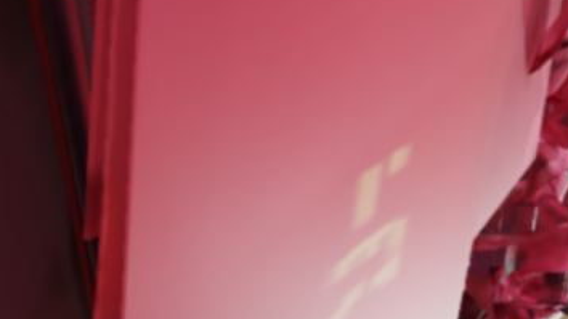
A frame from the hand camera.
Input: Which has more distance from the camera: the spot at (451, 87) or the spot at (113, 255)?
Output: the spot at (451, 87)
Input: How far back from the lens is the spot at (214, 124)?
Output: approximately 10.3 cm
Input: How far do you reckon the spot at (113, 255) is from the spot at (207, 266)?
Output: approximately 1.5 cm
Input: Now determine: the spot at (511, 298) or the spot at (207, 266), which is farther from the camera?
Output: the spot at (511, 298)
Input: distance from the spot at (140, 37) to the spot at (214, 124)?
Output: approximately 1.8 cm
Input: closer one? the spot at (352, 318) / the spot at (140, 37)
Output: the spot at (140, 37)
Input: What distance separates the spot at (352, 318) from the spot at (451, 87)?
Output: approximately 4.9 cm
